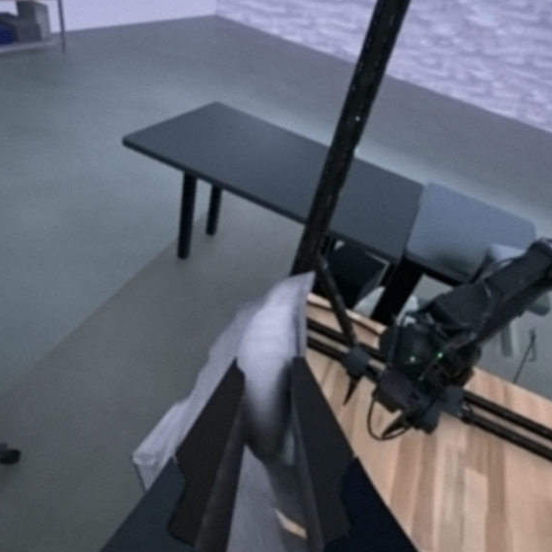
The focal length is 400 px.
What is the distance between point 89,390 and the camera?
1515mm

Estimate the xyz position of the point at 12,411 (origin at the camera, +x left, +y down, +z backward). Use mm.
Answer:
(901, 467, -1396)

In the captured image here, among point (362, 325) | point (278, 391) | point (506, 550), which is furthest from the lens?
point (362, 325)

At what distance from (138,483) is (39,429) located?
389 millimetres

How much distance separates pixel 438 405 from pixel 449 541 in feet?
0.827

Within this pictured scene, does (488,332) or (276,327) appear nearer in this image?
(276,327)

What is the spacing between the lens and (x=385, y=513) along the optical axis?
69mm

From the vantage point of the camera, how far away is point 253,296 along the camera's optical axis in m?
2.100

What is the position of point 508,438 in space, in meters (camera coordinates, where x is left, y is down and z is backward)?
(-0.489, 0.343, -0.824)

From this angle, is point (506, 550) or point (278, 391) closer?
point (278, 391)

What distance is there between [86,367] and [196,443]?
169.3cm

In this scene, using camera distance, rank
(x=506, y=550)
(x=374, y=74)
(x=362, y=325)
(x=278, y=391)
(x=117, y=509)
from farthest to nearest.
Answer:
(x=117, y=509) > (x=362, y=325) > (x=506, y=550) > (x=374, y=74) > (x=278, y=391)

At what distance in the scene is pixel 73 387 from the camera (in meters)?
1.511

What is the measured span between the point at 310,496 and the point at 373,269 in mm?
2028

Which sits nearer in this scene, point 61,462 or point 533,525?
point 533,525

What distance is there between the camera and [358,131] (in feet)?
2.014

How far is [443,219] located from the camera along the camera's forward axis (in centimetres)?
161.0

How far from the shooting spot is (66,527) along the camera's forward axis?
46.28 inches

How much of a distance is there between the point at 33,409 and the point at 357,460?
1.646 m

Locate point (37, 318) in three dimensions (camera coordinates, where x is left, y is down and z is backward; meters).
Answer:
(0.991, 0.180, -1.708)

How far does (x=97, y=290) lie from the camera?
189.8cm

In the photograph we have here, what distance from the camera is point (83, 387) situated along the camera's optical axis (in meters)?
1.519

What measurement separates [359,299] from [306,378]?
1981mm
